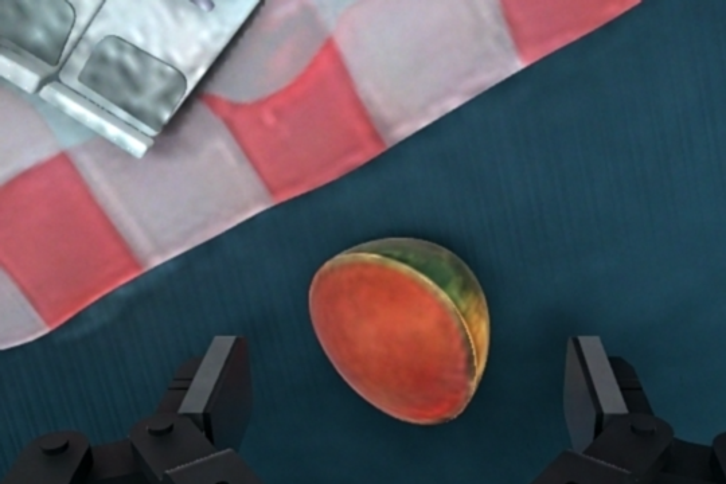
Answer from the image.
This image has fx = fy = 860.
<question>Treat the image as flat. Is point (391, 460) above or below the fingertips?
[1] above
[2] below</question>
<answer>2</answer>
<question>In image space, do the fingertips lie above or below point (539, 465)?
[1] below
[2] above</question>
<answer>2</answer>
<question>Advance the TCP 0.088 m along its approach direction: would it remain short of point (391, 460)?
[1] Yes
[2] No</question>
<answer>2</answer>
